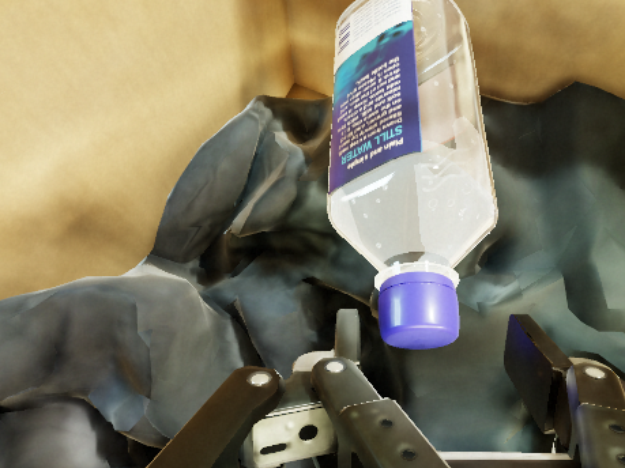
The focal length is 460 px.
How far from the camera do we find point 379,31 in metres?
0.211

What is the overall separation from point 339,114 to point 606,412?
15.8 cm

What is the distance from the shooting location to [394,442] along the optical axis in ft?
0.269

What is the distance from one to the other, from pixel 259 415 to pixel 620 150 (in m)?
0.237

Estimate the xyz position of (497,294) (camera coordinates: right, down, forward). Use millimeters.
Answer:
(87, 28, 209)

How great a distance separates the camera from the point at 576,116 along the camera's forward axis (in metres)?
0.243

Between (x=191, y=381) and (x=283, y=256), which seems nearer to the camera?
(x=191, y=381)

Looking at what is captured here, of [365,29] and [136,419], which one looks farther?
[365,29]

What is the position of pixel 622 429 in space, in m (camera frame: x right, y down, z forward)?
(0.060, 0.038, 0.083)

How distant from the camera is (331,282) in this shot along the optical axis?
227 millimetres

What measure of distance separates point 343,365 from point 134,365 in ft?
0.332

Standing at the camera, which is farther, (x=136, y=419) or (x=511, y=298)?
(x=511, y=298)

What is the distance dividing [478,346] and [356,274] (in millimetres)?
71

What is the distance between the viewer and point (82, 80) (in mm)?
192

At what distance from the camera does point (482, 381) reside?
230 millimetres

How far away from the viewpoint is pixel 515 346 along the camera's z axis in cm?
14.8

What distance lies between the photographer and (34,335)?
0.621 feet
